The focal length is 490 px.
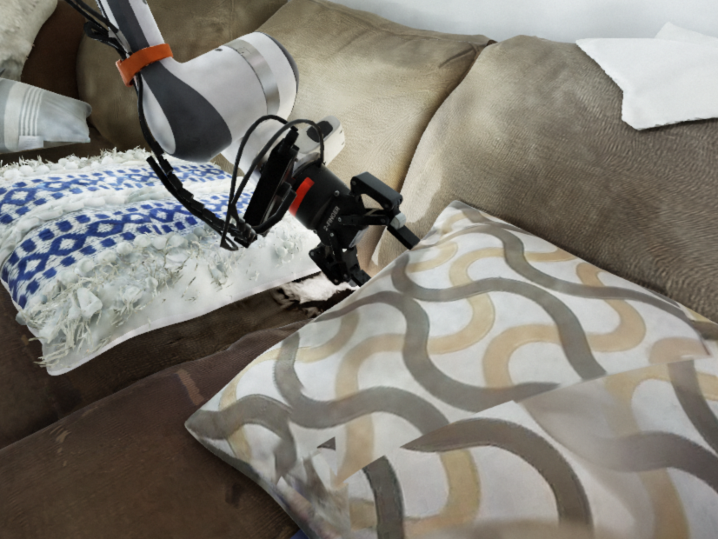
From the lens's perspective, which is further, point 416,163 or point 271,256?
point 416,163

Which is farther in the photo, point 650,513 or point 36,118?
point 36,118

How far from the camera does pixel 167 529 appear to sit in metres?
0.400

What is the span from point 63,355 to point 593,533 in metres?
0.445

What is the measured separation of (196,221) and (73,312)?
205mm

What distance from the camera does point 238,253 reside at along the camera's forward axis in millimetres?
611

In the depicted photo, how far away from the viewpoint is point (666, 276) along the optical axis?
541mm

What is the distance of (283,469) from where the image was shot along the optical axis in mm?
407

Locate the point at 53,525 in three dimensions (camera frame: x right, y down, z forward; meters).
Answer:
(-0.244, 0.204, 0.381)

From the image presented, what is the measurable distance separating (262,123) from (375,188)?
0.153 meters

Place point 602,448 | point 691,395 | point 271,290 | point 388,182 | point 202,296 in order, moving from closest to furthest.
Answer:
point 602,448
point 691,395
point 202,296
point 271,290
point 388,182

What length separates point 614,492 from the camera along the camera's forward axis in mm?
344

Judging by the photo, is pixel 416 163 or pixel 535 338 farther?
pixel 416 163

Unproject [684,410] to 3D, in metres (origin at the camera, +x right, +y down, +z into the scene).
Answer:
(0.247, 0.107, 0.386)

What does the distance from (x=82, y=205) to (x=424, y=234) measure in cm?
46.4

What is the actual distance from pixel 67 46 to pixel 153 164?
3.488 feet

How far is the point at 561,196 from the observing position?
61.2 cm

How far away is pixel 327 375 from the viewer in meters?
0.440

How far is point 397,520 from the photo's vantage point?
0.357 meters

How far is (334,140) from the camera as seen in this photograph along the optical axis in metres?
0.610

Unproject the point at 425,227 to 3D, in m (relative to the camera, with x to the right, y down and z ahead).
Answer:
(0.098, -0.064, 0.733)

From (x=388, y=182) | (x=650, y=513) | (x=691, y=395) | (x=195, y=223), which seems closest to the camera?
(x=650, y=513)

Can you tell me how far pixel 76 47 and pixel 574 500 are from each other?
1529mm
